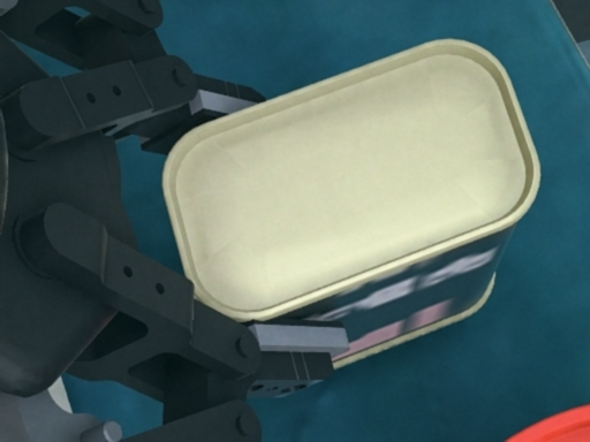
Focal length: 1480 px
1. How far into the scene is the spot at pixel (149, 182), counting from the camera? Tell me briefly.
Its depth is about 482 millimeters.
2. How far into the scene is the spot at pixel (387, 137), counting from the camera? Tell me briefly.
Its depth is about 353 millimeters.
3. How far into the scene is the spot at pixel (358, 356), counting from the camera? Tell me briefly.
Its depth is about 420 millimeters.
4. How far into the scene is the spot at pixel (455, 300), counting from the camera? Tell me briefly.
Its depth is about 405 millimeters.
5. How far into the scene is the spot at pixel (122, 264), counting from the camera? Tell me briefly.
Its depth is about 302 millimeters.
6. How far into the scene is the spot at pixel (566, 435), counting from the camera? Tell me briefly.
Its depth is about 339 millimeters.
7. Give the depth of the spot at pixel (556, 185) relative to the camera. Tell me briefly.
I'd estimate 481 millimeters.
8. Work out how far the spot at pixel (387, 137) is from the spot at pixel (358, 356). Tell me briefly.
~88 millimeters
